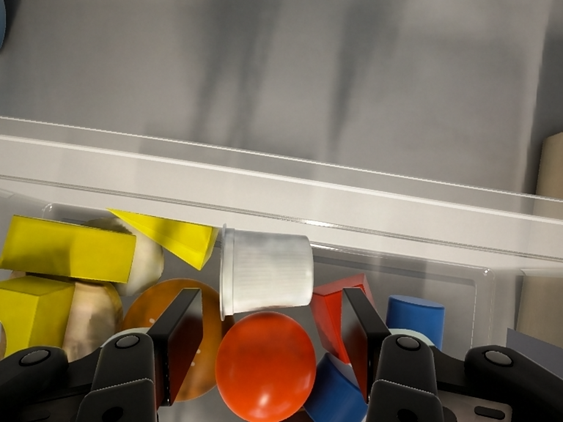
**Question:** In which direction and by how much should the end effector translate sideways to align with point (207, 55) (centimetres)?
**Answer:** Looks like 4.7 cm to the left.

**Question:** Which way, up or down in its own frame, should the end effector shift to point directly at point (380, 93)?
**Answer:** You'd move up.

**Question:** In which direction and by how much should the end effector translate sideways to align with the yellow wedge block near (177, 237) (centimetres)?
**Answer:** Looks like 5.2 cm to the left.

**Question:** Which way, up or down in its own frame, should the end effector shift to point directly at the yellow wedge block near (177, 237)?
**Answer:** Go up.

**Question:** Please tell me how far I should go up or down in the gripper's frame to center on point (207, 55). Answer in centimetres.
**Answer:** Shift 13.1 cm up.

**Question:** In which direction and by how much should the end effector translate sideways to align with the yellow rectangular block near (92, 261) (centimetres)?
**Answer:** Looks like 10.6 cm to the left.

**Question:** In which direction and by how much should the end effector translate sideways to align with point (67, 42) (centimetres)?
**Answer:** Looks like 14.3 cm to the left.

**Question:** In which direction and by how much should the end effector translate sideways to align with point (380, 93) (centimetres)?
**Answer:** Looks like 6.9 cm to the right.

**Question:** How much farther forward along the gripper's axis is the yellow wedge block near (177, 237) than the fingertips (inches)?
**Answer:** Roughly 1.5 in.

